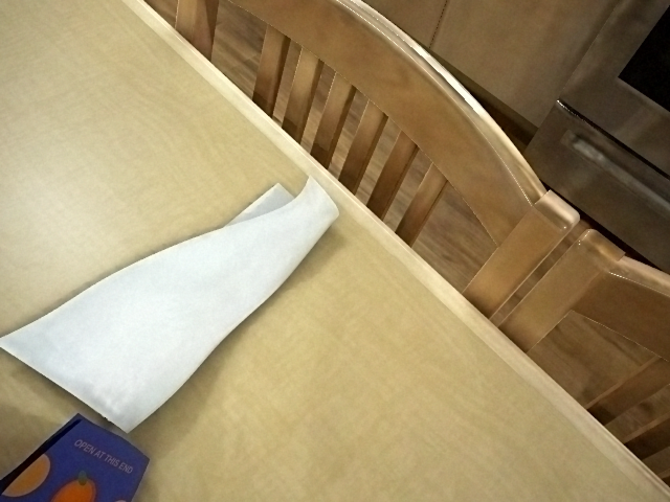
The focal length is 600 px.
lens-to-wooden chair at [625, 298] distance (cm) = 45.0
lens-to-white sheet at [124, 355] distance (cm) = 42.0
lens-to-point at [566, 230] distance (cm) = 45.3
